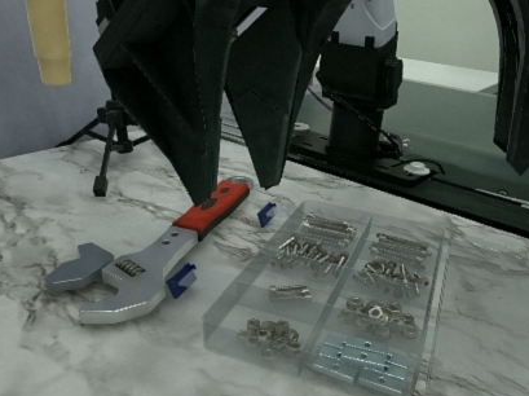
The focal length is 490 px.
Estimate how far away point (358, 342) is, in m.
0.294
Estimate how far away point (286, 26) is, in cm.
23.6
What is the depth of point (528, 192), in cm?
56.6
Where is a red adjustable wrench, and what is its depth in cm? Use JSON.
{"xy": [145, 281], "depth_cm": 33.3}
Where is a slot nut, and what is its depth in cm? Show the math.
Location: (349, 353)
Opposite edges: (341, 353), (385, 363)
Span in the image = sqrt((385 - 341)^2 + (363 - 353)^2) = 45 px
Real span: about 2.5 cm
Distance from the camera = focal length * real span / span in the image = 490 * 2.5 / 45 = 27.2 cm
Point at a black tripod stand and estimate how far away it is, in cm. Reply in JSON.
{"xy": [113, 121], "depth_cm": 52.4}
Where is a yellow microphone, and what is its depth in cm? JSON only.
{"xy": [51, 64], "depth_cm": 44.1}
